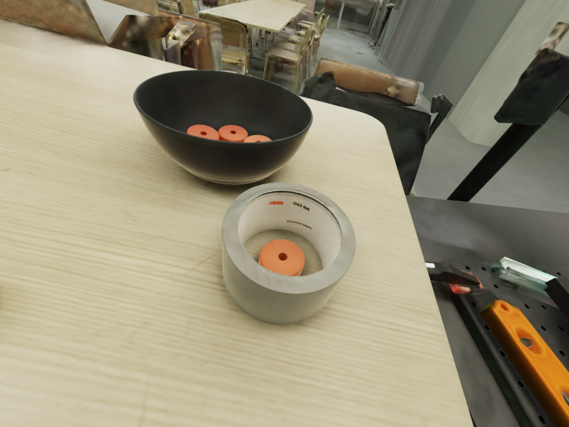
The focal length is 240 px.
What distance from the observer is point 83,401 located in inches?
4.83

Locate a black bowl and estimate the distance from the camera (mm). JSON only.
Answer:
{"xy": [194, 95], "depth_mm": 297}

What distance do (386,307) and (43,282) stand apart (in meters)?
0.239

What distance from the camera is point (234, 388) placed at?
13.4 cm

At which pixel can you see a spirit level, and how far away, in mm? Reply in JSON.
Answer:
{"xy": [507, 317], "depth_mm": 242}

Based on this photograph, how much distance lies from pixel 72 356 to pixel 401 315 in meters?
0.212

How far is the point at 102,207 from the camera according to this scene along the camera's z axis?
208 mm

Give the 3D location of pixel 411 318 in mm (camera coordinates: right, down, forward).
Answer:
(100, 82, 179)

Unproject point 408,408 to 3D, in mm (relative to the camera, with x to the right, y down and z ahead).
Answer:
(75, 117, 139)

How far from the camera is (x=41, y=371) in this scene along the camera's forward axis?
0.129 meters

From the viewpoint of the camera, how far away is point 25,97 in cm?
30.8

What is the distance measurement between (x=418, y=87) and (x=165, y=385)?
3.311 ft

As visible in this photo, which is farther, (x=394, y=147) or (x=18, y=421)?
(x=394, y=147)

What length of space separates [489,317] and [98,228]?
390mm

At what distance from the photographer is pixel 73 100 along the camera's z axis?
0.321m

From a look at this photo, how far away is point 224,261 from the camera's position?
6.03 inches

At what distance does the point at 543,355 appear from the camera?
0.218 m

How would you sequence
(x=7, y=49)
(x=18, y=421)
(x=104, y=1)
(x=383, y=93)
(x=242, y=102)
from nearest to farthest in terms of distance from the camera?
(x=18, y=421) < (x=242, y=102) < (x=7, y=49) < (x=104, y=1) < (x=383, y=93)

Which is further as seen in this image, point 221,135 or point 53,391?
point 221,135
